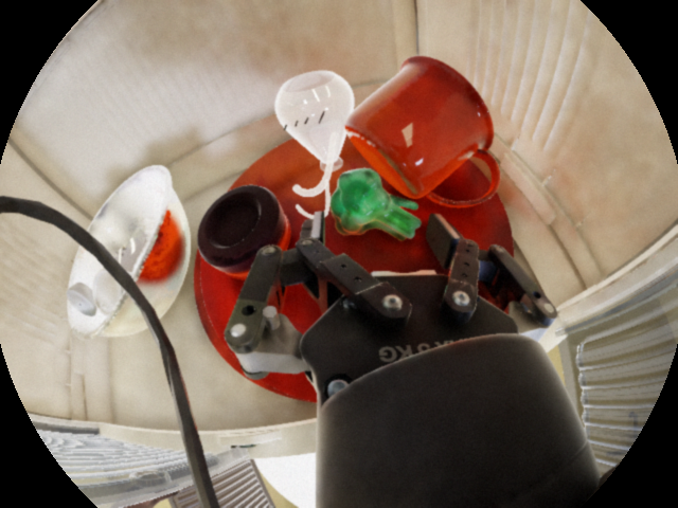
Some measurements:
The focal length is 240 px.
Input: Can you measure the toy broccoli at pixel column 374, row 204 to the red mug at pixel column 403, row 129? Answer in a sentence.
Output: Measured in 3D, the distance from the toy broccoli at pixel column 374, row 204 to the red mug at pixel column 403, row 129 is 48 mm.
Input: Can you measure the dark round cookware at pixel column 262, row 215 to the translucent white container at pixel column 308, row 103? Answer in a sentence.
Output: Measured in 3D, the distance from the dark round cookware at pixel column 262, row 215 to the translucent white container at pixel column 308, row 103 is 82 mm.
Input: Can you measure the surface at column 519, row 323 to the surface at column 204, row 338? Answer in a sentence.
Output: Measured in 3D, the distance from the surface at column 519, row 323 to the surface at column 204, row 338 is 213 mm.
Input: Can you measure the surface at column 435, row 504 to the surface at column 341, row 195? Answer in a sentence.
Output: Measured in 3D, the distance from the surface at column 435, row 504 to the surface at column 341, row 195 is 145 mm.
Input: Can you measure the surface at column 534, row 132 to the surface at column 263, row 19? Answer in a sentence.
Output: Measured in 3D, the distance from the surface at column 534, row 132 to the surface at column 263, row 19 is 229 mm.
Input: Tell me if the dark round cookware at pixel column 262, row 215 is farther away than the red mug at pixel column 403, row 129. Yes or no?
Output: yes
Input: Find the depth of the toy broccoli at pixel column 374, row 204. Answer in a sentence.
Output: The range from the camera to the toy broccoli at pixel column 374, row 204 is 142 mm.
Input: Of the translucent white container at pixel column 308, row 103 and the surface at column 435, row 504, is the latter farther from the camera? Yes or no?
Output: no
